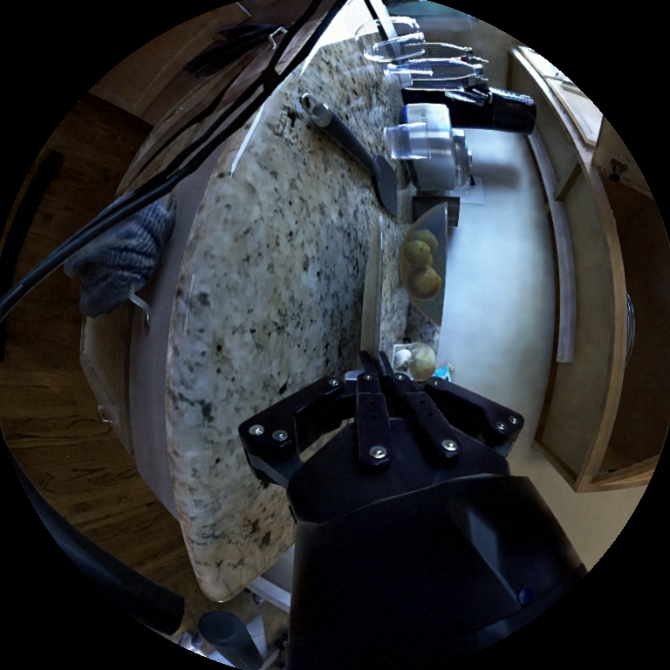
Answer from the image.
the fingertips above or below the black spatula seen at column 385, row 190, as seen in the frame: below
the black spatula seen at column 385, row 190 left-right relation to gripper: right
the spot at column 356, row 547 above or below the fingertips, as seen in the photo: below
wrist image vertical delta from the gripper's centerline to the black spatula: up 7.2 inches
